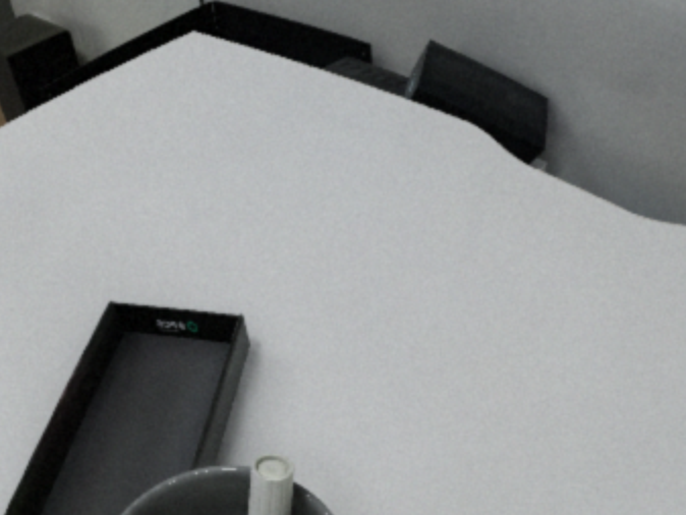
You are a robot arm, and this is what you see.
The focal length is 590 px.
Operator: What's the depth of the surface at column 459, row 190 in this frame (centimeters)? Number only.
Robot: 50.7
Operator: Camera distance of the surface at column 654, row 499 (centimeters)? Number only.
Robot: 29.7
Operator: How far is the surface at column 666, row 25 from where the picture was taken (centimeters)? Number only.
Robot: 63.3
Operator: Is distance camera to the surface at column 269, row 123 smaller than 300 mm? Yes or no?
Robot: No
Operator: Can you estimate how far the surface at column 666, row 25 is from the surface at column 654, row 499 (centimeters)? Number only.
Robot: 58.3
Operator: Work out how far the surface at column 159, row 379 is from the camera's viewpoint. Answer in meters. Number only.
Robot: 0.370
